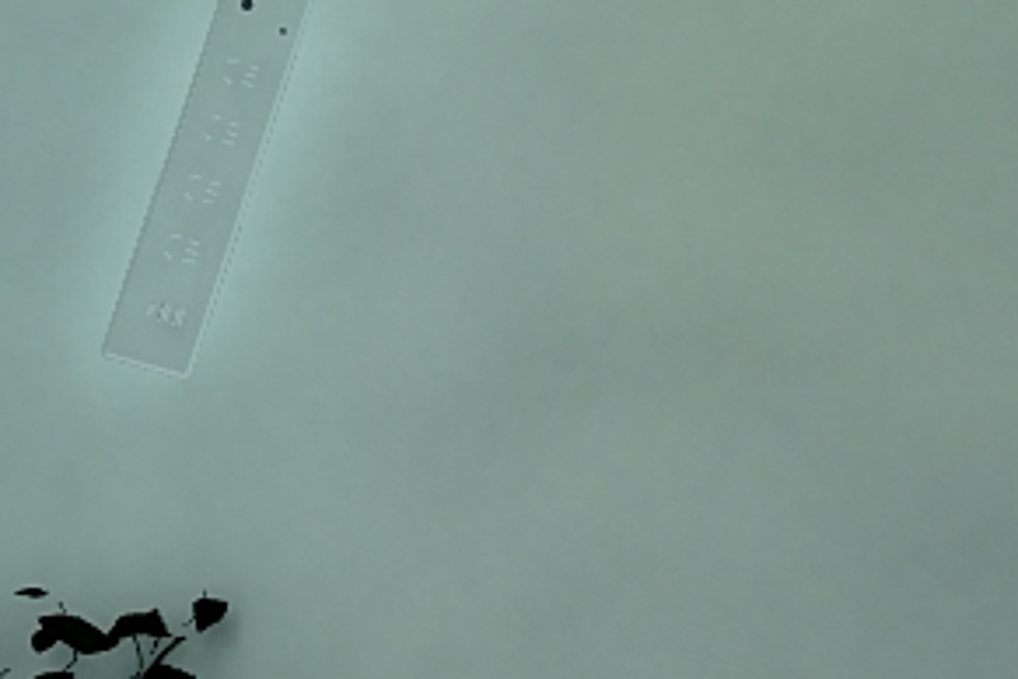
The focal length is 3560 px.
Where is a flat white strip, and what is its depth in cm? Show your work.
Position in the image: (218, 106)
Edges: (167, 150), (255, 179)
Span in the image = sqrt((255 - 167)^2 + (179 - 150)^2) = 93 px
True span: about 6.1 cm
Depth = focal length * true span / span in the image = 3560 * 6.1 / 93 = 233.5 cm
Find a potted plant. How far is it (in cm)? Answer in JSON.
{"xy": [78, 635], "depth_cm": 216.8}
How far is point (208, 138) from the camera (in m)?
2.343
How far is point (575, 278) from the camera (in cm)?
232.7
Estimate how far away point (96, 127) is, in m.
2.342
